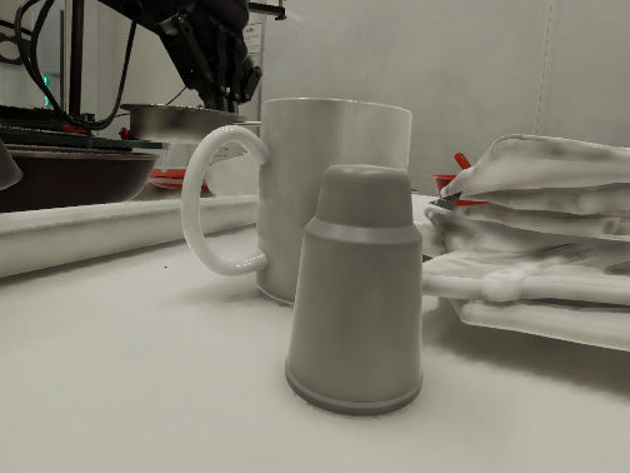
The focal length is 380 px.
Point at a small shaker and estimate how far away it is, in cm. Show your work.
Position in the image: (368, 338)
Endpoints: (350, 415), (365, 227)
Apparent size = √((365 − 350)² + (415 − 227)²) = 189 px
Physical size ≈ 5.3 cm
Depth = focal length × physical size / apparent size = 380 × 5.3 / 189 = 10.7 cm
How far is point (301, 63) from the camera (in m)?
1.659
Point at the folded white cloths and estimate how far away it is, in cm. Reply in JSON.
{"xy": [626, 327], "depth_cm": 12.3}
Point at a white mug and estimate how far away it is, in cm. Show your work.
Position in the image: (364, 128)
Endpoints: (208, 269), (352, 100)
Apparent size = √((352 − 208)² + (269 − 100)²) = 222 px
Physical size ≈ 10.3 cm
Depth = focal length × physical size / apparent size = 380 × 10.3 / 222 = 17.6 cm
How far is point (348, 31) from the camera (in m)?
1.534
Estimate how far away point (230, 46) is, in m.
0.383
